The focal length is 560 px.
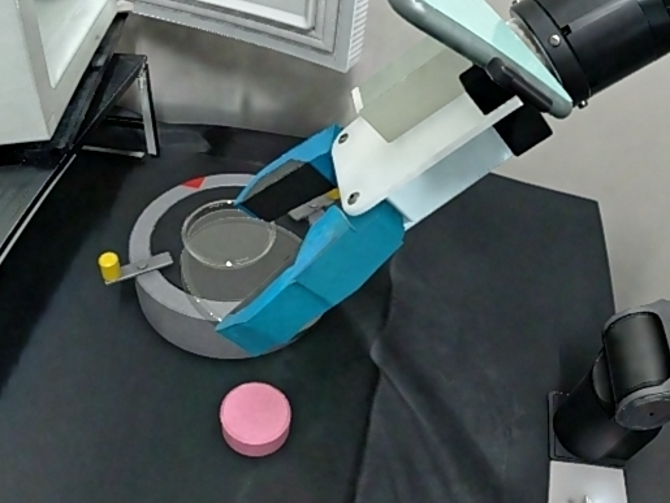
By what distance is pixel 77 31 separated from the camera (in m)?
0.529

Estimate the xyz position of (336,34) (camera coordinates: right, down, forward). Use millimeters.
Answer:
(5, -223, 545)

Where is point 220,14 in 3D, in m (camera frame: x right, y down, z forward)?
(-0.125, -0.274, 0.593)

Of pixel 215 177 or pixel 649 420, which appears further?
pixel 215 177

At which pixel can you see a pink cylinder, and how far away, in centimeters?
[260, 432], 45.6 centimeters

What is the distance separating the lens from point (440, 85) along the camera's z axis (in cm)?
24.2

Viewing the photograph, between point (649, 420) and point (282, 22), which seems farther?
point (282, 22)

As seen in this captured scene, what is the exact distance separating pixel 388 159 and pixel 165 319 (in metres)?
0.337

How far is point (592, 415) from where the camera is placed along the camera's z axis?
0.460 metres

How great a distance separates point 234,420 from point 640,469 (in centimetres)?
42.8

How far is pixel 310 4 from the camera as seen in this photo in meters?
0.527

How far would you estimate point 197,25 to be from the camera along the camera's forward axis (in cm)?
62.4

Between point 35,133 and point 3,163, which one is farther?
point 3,163

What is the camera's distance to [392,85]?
0.241 meters

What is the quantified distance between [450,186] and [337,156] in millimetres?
70

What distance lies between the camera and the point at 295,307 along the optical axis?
267mm

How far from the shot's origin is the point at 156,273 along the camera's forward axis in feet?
1.717

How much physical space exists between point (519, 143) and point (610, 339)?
11.84 inches
